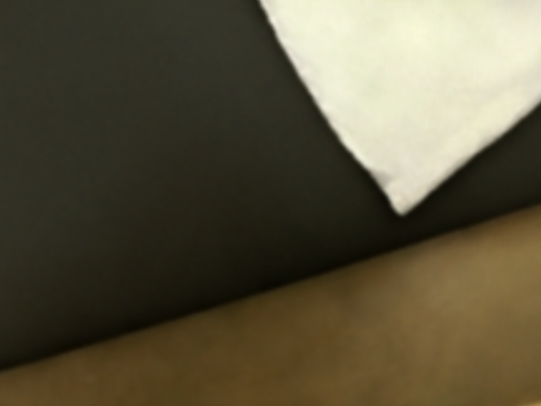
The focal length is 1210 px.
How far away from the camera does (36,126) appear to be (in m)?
0.595

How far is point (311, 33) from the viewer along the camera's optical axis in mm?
603

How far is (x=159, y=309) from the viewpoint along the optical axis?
2.012 ft

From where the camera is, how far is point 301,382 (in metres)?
0.452

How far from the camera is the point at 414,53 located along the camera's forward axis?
609 mm

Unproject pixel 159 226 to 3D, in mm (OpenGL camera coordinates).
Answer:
(-56, -12, -609)

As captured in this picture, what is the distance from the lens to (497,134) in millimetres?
620

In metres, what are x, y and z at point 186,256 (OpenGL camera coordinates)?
(-0.042, -0.027, -0.613)

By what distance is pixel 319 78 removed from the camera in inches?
23.91

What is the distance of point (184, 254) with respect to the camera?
2.009 ft

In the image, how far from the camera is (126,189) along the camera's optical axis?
1.984ft
